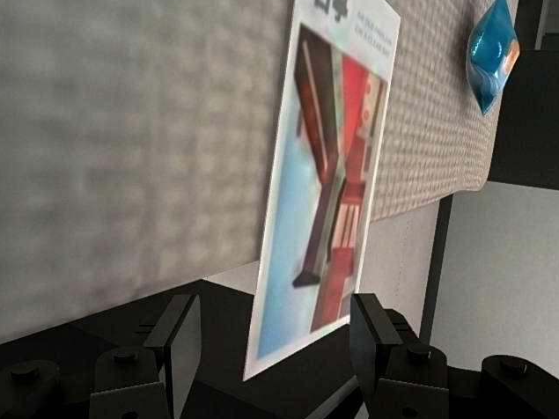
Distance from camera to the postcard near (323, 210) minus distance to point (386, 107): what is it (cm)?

-3.9 cm

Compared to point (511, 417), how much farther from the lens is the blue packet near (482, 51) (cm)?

21.3 cm

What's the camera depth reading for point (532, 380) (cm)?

9.4 cm

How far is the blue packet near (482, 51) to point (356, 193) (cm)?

16.8 cm

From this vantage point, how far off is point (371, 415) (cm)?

7.5 cm

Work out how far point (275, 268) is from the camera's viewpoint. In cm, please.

16.0 cm

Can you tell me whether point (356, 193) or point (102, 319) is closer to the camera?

point (356, 193)

